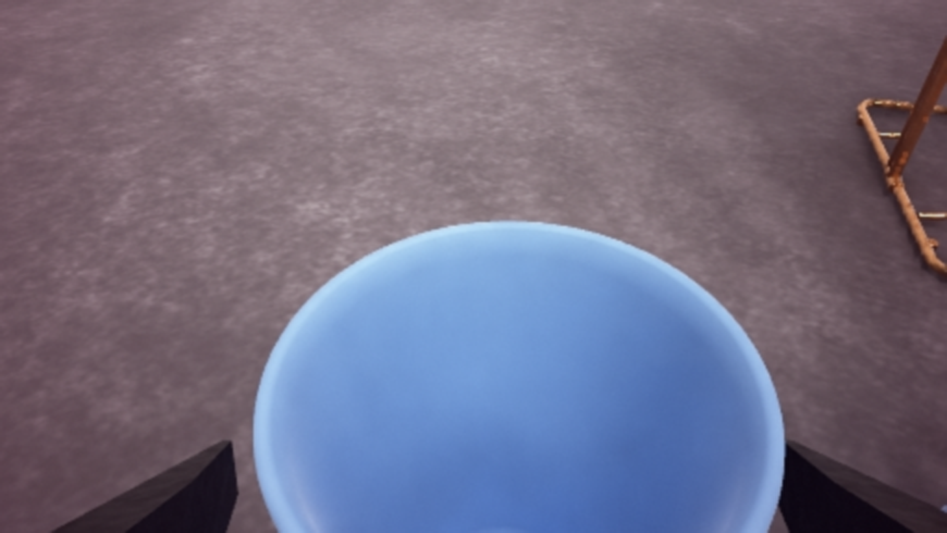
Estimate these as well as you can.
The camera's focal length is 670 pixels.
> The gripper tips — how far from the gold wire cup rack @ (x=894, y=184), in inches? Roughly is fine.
It's 11in.
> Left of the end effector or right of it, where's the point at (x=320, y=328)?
The answer is left.
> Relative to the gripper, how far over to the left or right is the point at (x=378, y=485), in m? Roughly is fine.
Should be 0.03m to the left.
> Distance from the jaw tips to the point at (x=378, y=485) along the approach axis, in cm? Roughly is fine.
3cm from the fingertips.
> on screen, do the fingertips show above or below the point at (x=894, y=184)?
In the camera image, the fingertips are below the point at (x=894, y=184).
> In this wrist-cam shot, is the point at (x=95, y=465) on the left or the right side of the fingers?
Left, no doubt.
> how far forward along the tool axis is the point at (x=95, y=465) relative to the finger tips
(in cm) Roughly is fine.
Approx. 9cm.
